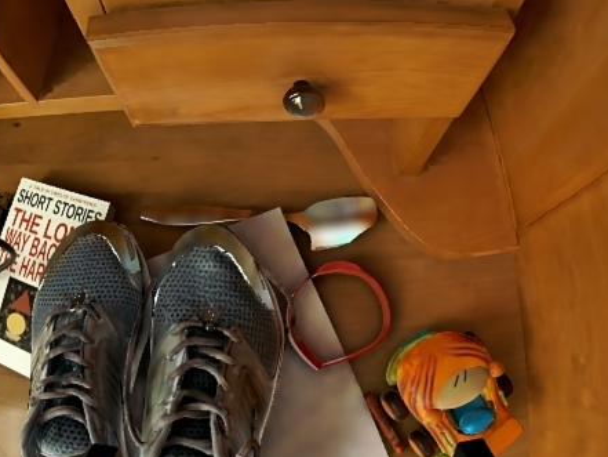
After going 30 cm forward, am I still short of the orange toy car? Nope.
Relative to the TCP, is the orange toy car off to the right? Yep.
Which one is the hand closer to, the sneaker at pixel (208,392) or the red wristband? The sneaker.
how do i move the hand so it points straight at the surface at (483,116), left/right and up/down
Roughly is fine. 21 cm to the right, 8 cm up.
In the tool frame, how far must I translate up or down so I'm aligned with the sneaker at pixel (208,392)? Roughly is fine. 9 cm down.
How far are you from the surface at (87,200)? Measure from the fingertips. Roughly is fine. 33 cm.
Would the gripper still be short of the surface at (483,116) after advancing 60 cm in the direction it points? Nope.
